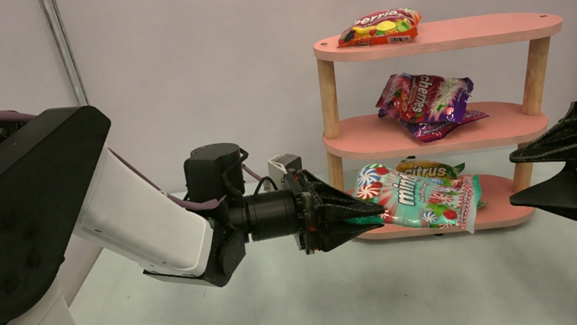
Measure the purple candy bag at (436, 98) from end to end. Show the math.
True size ≈ 14.6 cm
Opposite edges: (380, 95), (467, 101)
Size in the image = sqrt((467 - 380)^2 + (101 - 95)^2) = 87 px
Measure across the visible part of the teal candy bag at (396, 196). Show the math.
True size ≈ 14.5 cm
Opposite edges: (353, 192), (476, 206)
Size in the image = sqrt((476 - 353)^2 + (206 - 192)^2) = 124 px
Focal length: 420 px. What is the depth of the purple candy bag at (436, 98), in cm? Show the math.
Distance = focal length * true size / size in the image = 420 * 14.6 / 87 = 70.5 cm
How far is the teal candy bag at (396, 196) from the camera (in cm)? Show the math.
Distance = focal length * true size / size in the image = 420 * 14.5 / 124 = 49.1 cm
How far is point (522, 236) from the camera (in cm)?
76.4
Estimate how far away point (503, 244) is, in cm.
75.0
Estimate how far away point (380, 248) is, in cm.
78.5
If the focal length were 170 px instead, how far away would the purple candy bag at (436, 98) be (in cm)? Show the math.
Distance = focal length * true size / size in the image = 170 * 14.6 / 87 = 28.5 cm
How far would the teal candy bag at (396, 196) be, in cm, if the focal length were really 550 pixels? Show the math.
Distance = focal length * true size / size in the image = 550 * 14.5 / 124 = 64.3 cm
